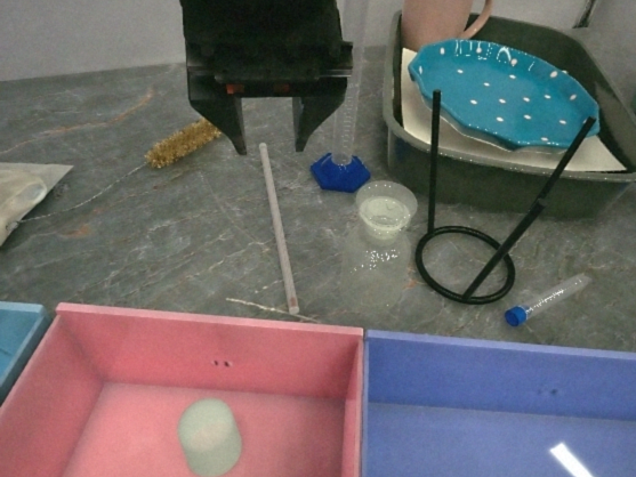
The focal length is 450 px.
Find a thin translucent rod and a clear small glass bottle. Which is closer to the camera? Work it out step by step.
Thin translucent rod: pixel (288, 272), depth ≈ 33.2 cm
Clear small glass bottle: pixel (379, 269), depth ≈ 28.6 cm
Comparison: 28.6 < 33.2
Answer: clear small glass bottle
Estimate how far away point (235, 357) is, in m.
0.240
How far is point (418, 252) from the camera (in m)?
0.362
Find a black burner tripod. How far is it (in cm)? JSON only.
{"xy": [509, 242], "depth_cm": 26.2}
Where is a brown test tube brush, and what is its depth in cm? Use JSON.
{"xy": [168, 145], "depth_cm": 40.9}
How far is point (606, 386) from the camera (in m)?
0.252
